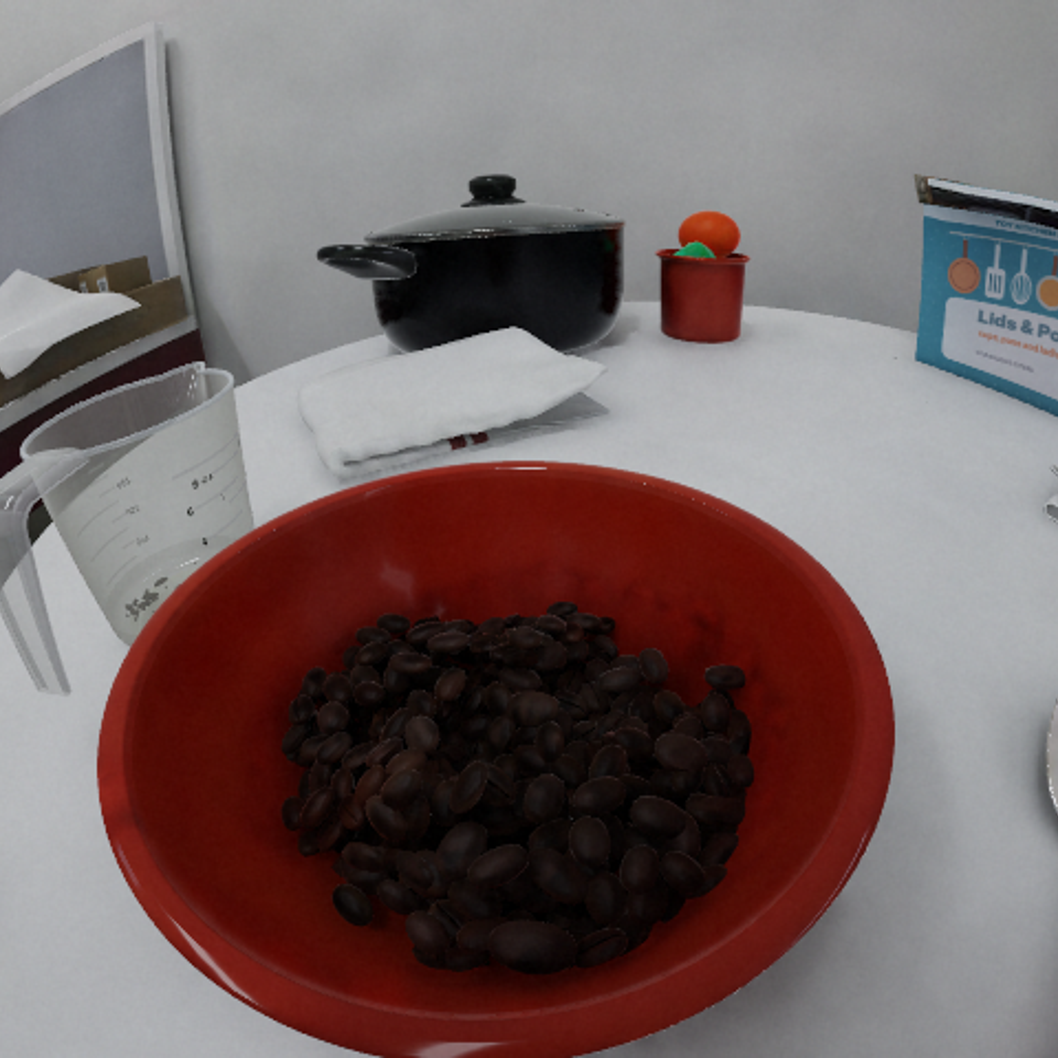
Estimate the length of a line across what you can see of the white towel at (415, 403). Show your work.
Physical size ≈ 17.6 cm
Endpoints: (310, 430), (588, 361)
Size in pixels = √((588 − 310)² + (430 − 361)²) = 286 px
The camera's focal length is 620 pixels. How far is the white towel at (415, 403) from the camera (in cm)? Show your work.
Distance from the camera = focal length × physical size ÷ size in pixels = 620 × 17.6 ÷ 286 = 38.2 cm
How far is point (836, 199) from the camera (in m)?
0.798
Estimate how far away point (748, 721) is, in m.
0.138
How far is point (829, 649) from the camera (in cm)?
12.0
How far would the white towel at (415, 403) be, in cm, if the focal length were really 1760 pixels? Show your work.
Distance from the camera = focal length × physical size ÷ size in pixels = 1760 × 17.6 ÷ 286 = 108.3 cm
